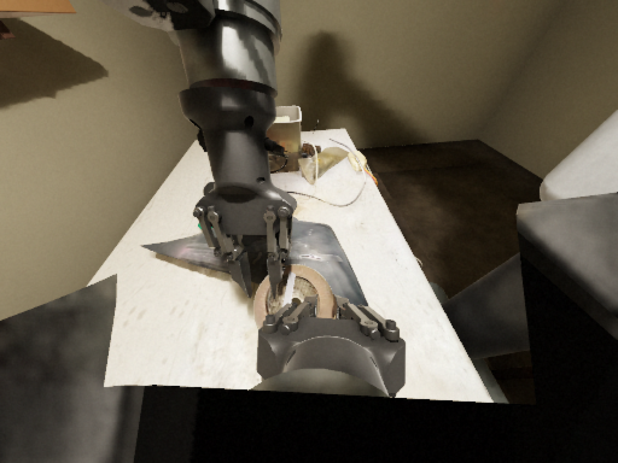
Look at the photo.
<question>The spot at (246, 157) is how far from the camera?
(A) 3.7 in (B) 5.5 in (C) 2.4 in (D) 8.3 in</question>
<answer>B</answer>
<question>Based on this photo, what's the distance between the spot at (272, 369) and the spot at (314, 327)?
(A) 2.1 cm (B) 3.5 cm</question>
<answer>B</answer>
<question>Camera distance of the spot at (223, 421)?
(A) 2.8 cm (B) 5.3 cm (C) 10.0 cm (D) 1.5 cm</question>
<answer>D</answer>
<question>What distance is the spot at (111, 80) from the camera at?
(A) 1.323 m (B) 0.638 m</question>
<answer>B</answer>
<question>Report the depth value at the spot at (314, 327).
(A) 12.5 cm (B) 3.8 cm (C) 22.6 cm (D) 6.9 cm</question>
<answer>A</answer>
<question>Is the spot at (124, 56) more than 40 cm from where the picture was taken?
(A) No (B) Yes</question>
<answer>B</answer>
